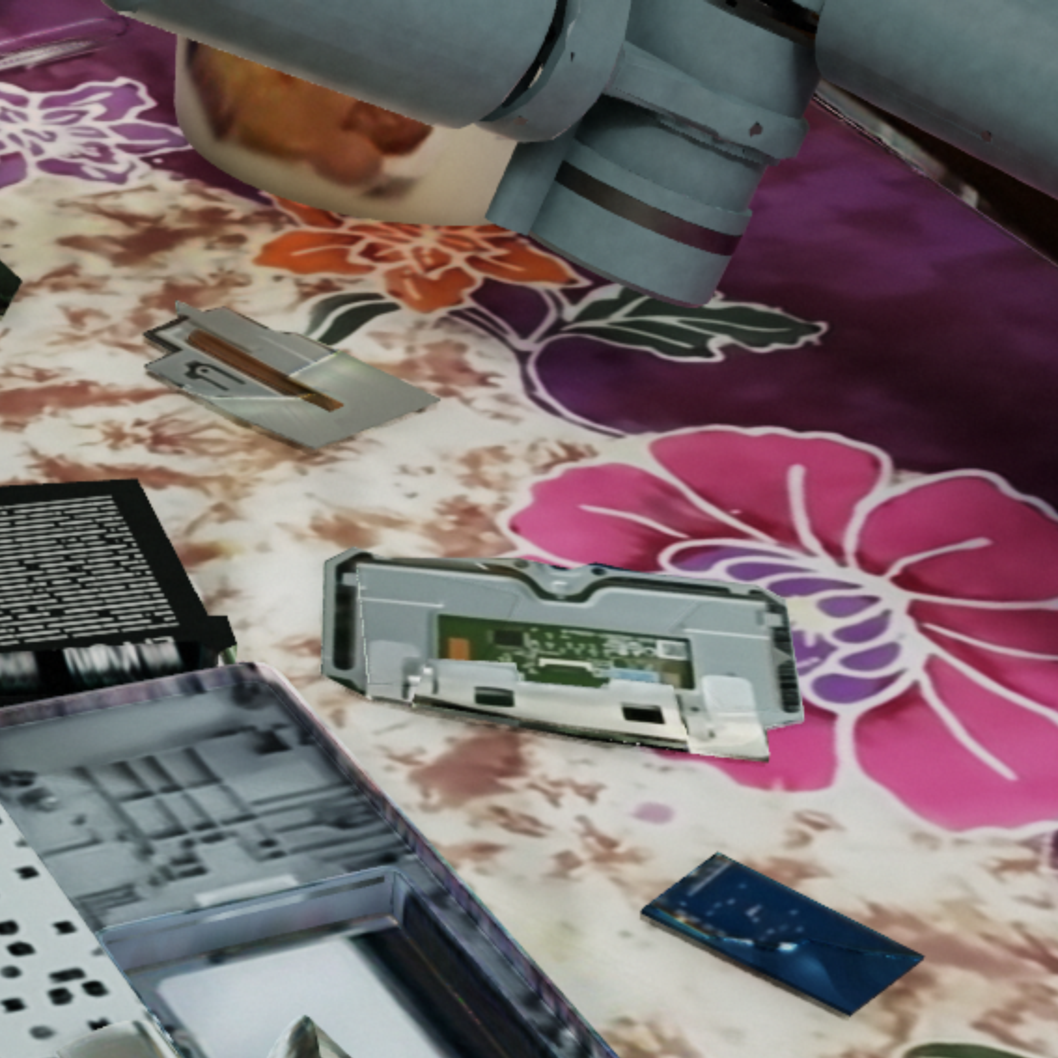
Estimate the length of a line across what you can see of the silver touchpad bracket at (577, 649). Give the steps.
Physical span ≈ 12.1 cm
Endpoints: (323, 617), (798, 677)
Apparent span = sqrt((798 - 323)^2 + (677 - 617)^2) = 479 px
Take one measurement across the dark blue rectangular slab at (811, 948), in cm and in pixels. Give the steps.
Physical span ≈ 5.3 cm
Endpoints: (677, 881), (887, 986)
Apparent span = sqrt((887 - 677)^2 + (986 - 881)^2) = 235 px
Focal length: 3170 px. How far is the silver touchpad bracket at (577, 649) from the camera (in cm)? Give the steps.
Depth = focal length * physical span / apparent span = 3170 * 12.1 / 479 = 80.1 cm
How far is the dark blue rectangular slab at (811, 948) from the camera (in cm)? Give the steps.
Depth = focal length * physical span / apparent span = 3170 * 5.3 / 235 = 71.5 cm
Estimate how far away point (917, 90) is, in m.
0.816
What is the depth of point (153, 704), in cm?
72.9
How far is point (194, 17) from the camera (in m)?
0.784
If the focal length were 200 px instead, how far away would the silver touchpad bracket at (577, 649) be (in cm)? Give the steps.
Depth = focal length * physical span / apparent span = 200 * 12.1 / 479 = 5.1 cm
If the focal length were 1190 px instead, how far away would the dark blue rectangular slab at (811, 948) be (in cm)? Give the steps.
Depth = focal length * physical span / apparent span = 1190 * 5.3 / 235 = 26.8 cm
